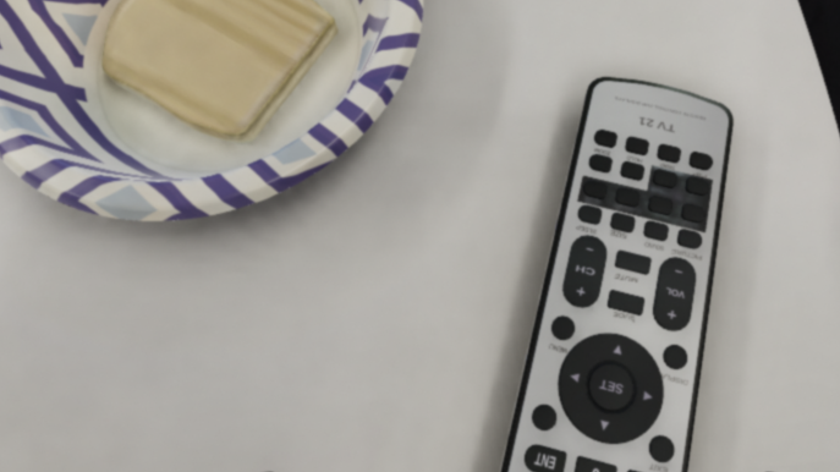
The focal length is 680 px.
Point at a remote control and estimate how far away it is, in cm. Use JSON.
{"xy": [657, 164], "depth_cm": 21.7}
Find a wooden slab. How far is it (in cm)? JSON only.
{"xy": [215, 58], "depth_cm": 24.6}
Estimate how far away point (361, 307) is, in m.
0.223
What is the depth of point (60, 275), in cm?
22.8
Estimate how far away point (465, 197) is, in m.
0.237
